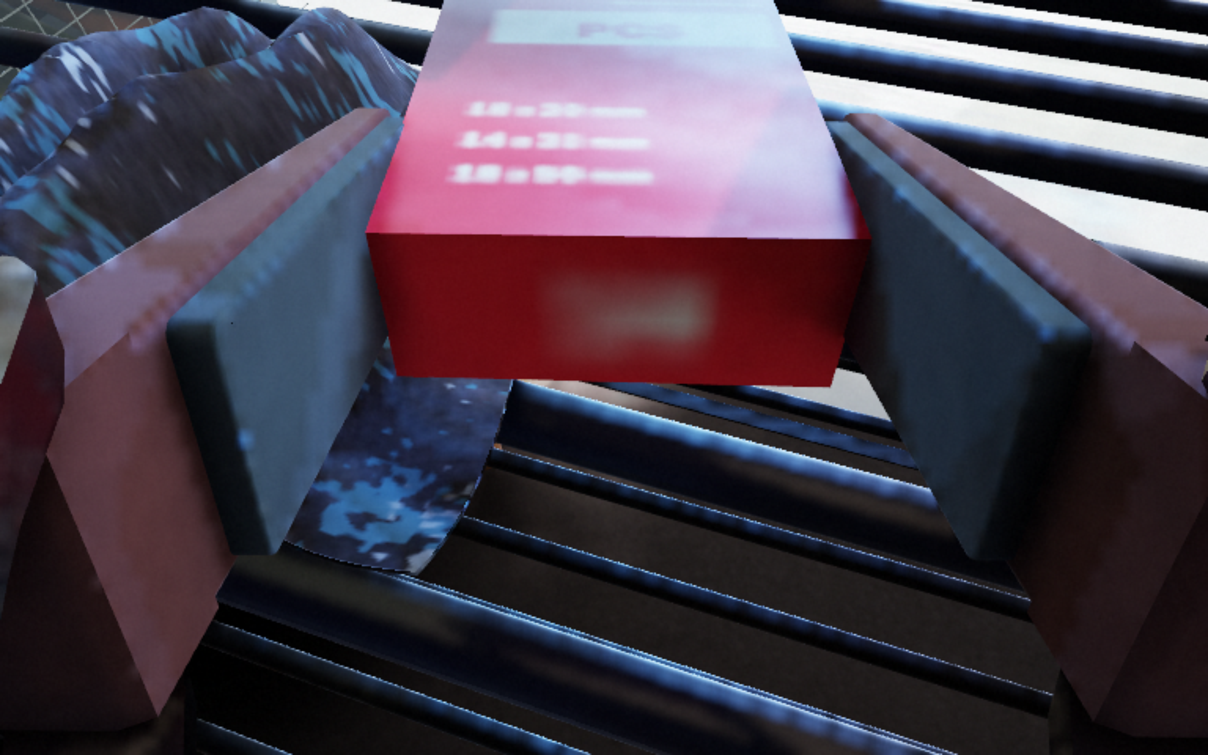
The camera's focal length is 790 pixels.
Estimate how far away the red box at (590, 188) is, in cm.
8.7
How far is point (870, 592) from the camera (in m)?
0.657
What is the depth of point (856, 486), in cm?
14.4
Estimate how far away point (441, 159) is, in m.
0.090
